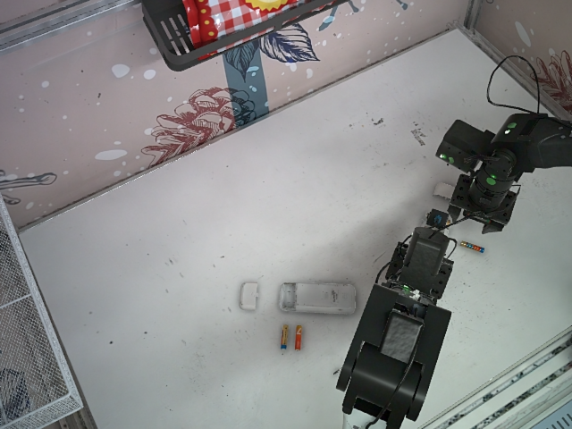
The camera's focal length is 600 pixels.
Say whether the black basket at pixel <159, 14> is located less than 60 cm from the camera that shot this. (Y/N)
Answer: N.
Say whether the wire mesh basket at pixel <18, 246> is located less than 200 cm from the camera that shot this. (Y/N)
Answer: Y.
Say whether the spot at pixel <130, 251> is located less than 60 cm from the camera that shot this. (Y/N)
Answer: N.
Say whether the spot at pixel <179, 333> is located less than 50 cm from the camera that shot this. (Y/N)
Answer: N.
